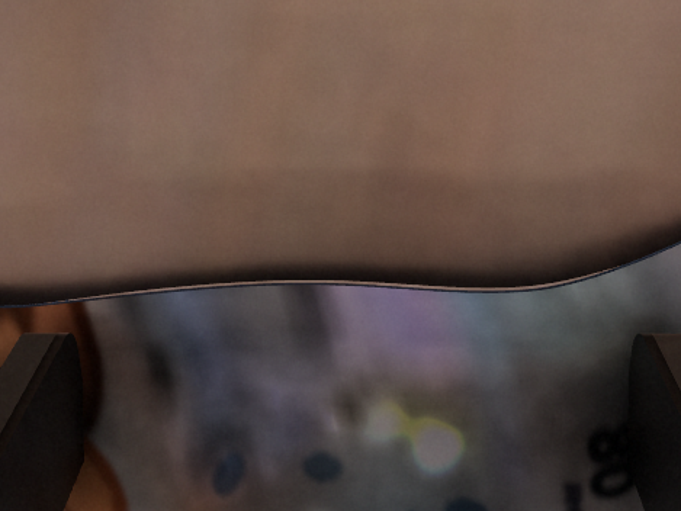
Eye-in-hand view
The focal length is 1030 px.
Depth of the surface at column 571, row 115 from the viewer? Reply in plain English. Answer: The surface at column 571, row 115 has a depth from the camera of 15.9 cm.
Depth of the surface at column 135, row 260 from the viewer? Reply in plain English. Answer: The surface at column 135, row 260 has a depth from the camera of 17.2 cm.
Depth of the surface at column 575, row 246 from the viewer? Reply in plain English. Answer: The surface at column 575, row 246 has a depth from the camera of 16.9 cm.
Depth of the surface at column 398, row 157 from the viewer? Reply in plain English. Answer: The surface at column 398, row 157 has a depth from the camera of 16.3 cm.
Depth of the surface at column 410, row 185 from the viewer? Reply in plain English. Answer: The surface at column 410, row 185 has a depth from the camera of 16.5 cm.
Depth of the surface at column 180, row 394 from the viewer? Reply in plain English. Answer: The surface at column 180, row 394 has a depth from the camera of 15.7 cm.
